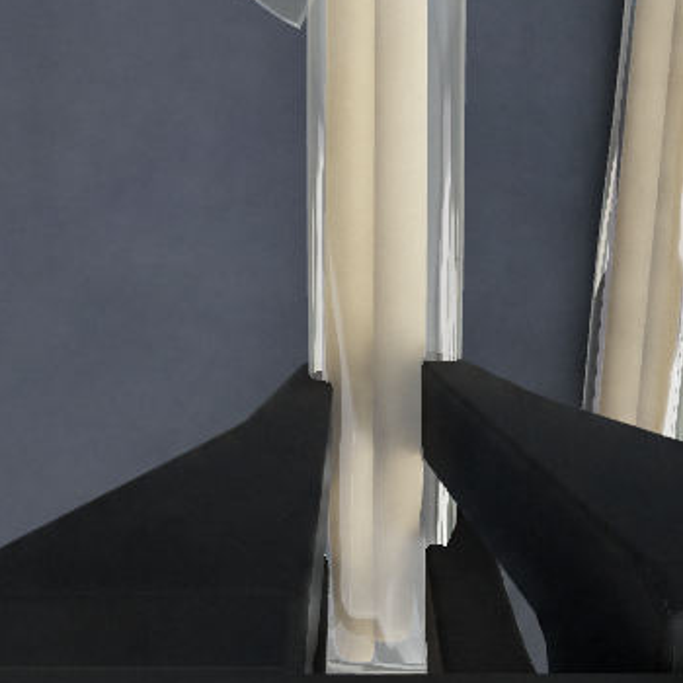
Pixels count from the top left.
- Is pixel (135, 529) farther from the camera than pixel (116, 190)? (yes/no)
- No
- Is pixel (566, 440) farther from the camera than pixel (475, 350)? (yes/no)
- No
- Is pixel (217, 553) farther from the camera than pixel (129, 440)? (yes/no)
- No
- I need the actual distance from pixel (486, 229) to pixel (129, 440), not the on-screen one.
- About 6.3 cm
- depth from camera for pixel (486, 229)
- About 17.2 cm
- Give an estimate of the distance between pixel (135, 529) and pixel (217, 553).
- About 0.6 cm
